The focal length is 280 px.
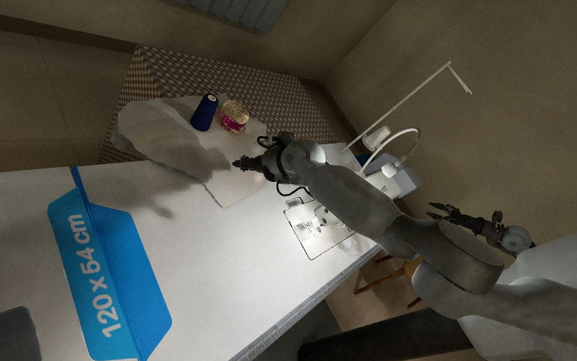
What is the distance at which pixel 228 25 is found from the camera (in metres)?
2.21

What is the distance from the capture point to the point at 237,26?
7.422 ft

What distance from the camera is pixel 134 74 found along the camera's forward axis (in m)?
1.00

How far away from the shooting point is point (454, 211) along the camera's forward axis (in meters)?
1.16

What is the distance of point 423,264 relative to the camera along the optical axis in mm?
440

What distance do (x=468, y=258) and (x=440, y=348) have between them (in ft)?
2.05

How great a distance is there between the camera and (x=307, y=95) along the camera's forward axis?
1568 mm

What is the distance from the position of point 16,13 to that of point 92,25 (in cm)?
33.4

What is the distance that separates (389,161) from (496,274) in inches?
32.42

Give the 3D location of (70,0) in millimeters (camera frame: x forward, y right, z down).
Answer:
(1547, -1183, -977)

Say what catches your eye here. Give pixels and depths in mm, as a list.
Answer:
- cream hat-shaped pincushion (227,118): 916 mm
- navy thread cone (207,105): 801 mm
- white thread cone (379,134): 1233 mm

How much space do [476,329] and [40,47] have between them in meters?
2.33

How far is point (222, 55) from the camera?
8.004 feet

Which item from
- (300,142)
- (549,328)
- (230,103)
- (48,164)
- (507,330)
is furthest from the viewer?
(48,164)

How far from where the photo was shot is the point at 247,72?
4.269 feet

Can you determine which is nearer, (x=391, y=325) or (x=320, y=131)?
(x=391, y=325)

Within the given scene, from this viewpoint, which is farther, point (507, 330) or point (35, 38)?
point (35, 38)

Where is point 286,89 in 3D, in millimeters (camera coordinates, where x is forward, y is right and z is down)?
(1455, -8, -465)
